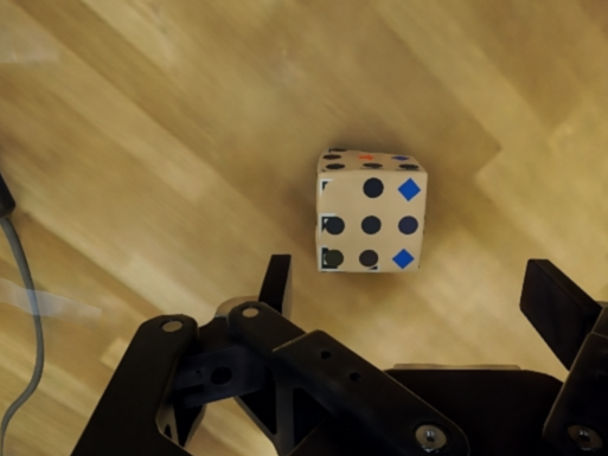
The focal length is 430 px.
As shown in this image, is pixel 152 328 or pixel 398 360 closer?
pixel 152 328

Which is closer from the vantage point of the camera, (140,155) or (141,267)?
(140,155)

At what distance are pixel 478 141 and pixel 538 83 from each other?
47 mm

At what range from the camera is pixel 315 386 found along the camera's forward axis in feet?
0.271

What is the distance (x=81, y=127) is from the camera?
26.9 centimetres

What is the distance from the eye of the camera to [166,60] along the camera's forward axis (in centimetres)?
25.2

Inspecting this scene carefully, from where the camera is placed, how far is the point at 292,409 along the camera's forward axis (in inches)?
3.64

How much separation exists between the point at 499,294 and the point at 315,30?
8.34 inches

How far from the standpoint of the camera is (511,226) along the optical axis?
272 mm

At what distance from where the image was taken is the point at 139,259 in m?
0.298

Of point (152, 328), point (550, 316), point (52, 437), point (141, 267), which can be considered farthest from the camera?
point (52, 437)

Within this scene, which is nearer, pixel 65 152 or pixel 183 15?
pixel 183 15

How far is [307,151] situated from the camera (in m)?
0.264

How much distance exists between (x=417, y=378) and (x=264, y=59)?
8.22 inches

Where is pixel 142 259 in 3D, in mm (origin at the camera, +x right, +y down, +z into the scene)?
(-108, 22, 298)

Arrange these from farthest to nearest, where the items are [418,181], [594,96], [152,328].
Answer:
[594,96] → [418,181] → [152,328]

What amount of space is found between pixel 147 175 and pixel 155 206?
20 millimetres

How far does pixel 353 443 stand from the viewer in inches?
2.97

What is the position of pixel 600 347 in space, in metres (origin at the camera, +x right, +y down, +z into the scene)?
(0.065, 0.026, 0.087)

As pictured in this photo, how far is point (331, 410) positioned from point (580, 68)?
0.255 metres

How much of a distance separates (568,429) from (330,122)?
215 mm

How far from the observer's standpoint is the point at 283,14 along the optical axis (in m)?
0.238

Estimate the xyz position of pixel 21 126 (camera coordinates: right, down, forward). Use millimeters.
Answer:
(-168, -61, 272)
